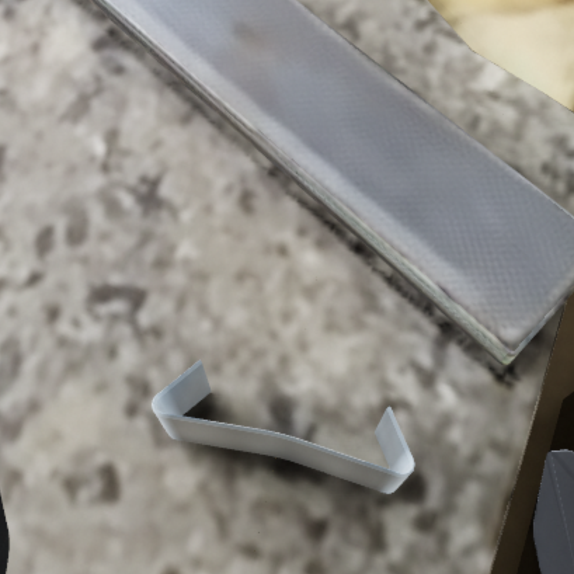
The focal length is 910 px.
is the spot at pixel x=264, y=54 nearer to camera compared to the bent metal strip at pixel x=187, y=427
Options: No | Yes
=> No
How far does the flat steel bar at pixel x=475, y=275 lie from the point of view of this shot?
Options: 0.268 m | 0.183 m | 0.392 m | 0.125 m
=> 0.183 m
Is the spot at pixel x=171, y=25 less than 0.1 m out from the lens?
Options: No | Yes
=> No
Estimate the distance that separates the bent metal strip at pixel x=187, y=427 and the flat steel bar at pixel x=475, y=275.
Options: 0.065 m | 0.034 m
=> 0.065 m
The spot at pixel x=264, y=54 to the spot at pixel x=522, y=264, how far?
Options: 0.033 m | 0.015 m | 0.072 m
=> 0.072 m
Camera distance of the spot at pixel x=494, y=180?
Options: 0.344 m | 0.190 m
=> 0.190 m
